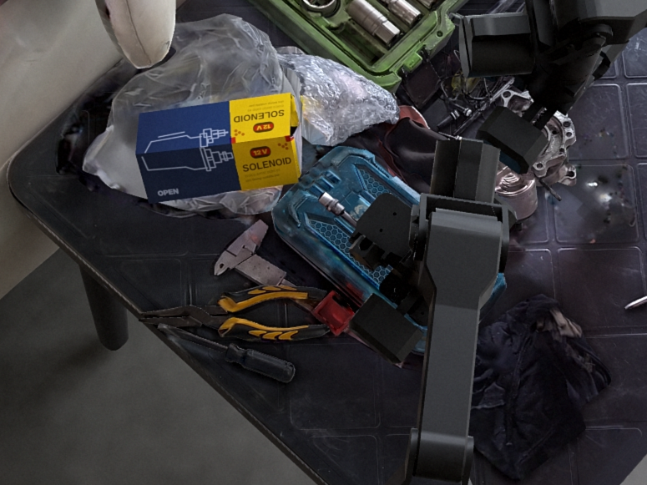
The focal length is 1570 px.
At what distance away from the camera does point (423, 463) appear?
120.8 cm

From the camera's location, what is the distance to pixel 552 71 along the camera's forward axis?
1459 mm

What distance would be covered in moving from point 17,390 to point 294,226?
80.2cm

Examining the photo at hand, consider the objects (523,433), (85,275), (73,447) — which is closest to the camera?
(523,433)

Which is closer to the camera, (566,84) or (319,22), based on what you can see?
(566,84)

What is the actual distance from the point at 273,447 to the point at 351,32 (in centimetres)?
75.5

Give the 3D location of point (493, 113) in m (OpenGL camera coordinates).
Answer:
(0.165, 0.125, -1.519)

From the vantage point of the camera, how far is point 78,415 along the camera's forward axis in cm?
231.3

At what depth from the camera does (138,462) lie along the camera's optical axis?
2294mm

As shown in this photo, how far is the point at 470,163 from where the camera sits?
135.2cm

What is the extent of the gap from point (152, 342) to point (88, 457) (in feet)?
0.636

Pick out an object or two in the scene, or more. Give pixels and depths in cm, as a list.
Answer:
- caliper [250,262]: 171.2 cm
- dark rag [531,406]: 166.3 cm
- deep socket [385,33]: 177.3 cm
- bubble wrap [338,118]: 170.1 cm
- needle nose pliers [255,330]: 167.9 cm

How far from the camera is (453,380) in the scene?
1237 mm

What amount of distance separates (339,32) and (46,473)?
0.866 metres

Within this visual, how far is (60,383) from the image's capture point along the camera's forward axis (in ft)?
7.634

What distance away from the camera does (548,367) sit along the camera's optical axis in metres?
1.679

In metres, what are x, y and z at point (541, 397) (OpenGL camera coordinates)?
(0.232, -0.165, -1.667)

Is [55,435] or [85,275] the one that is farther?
[55,435]
